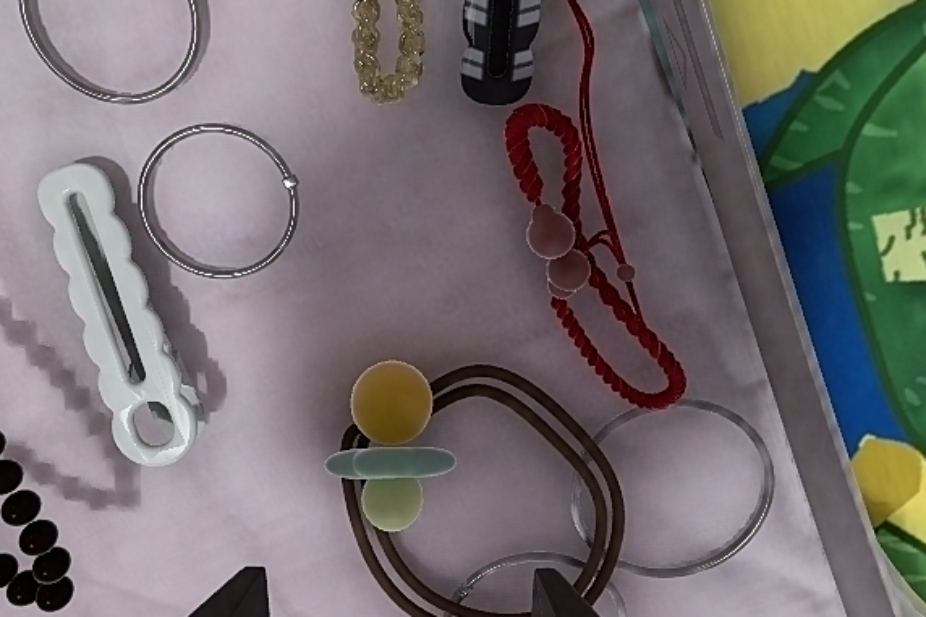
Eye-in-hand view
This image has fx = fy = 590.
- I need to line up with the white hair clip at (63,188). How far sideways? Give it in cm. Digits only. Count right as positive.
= -6.3
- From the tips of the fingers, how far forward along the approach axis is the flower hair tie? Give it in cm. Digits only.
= 2.4
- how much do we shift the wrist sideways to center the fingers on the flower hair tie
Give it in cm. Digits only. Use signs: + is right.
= -0.3
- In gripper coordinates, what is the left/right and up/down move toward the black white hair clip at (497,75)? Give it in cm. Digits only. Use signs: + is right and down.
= +1.7, -7.4
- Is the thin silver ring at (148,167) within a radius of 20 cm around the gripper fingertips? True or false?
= true
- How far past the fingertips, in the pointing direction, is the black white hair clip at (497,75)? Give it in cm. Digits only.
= 4.7
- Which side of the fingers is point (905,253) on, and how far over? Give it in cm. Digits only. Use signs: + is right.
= +9.4
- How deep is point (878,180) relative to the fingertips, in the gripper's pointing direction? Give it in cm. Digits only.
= 3.9
